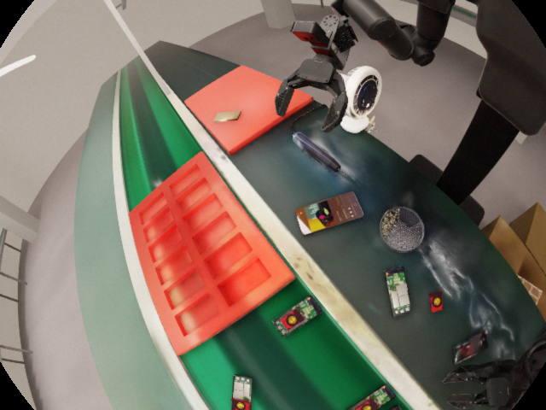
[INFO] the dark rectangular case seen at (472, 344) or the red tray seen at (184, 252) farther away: The red tray.
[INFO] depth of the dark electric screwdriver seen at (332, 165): 572 millimeters.
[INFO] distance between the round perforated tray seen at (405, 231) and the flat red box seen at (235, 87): 904 millimeters.
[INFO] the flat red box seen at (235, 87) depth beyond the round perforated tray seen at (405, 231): 442 millimeters.
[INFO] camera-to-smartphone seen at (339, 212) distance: 526 millimeters.
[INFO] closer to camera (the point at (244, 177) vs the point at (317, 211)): The point at (317, 211).
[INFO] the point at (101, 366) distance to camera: 463 millimeters.
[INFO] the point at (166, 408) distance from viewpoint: 374 millimeters.
